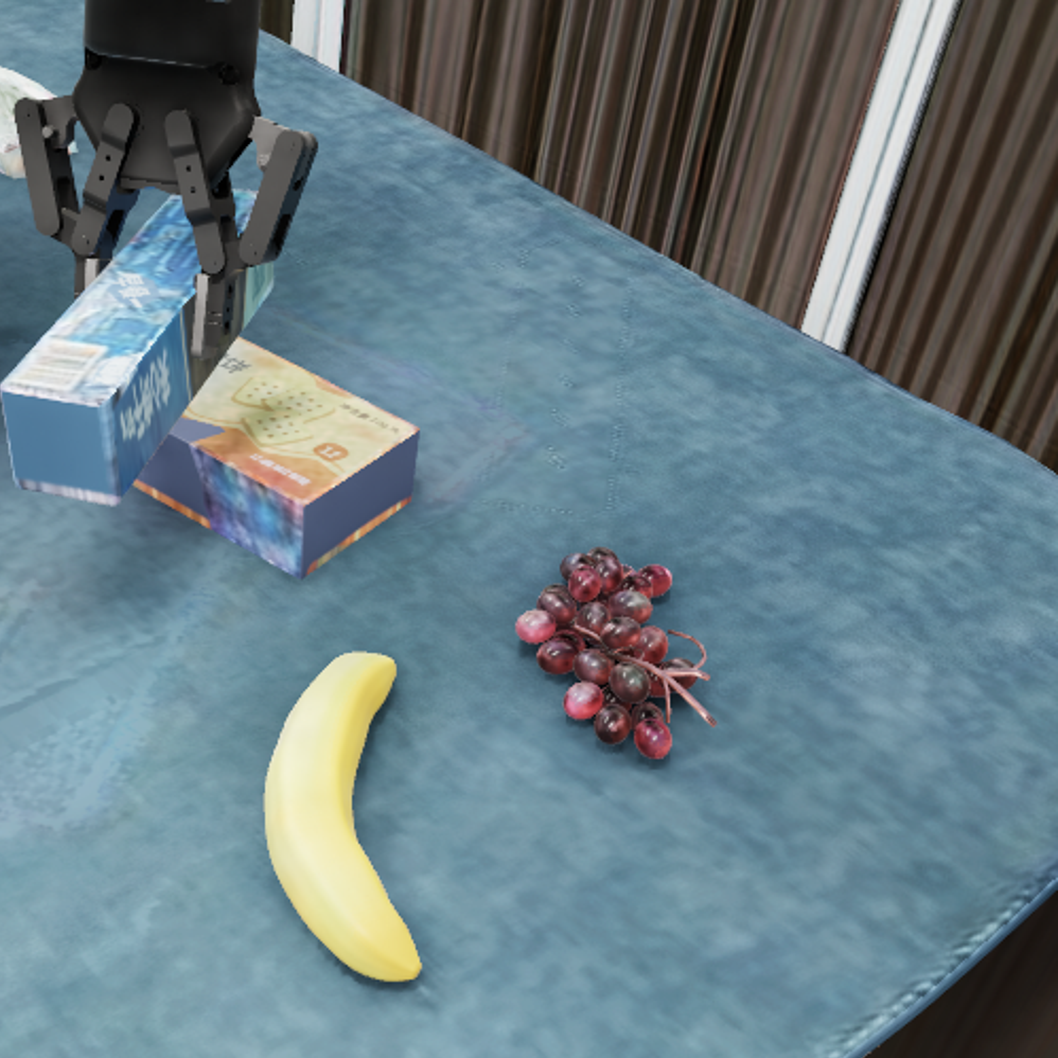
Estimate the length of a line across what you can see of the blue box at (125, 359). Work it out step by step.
Actual size ≈ 7.0 cm
Edges: (63, 315), (188, 405)
Size in pixels = √((188 − 63)² + (405 − 315)²) = 154 px
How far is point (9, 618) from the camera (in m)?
0.78
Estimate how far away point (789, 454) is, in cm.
93.8
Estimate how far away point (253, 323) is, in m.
1.00
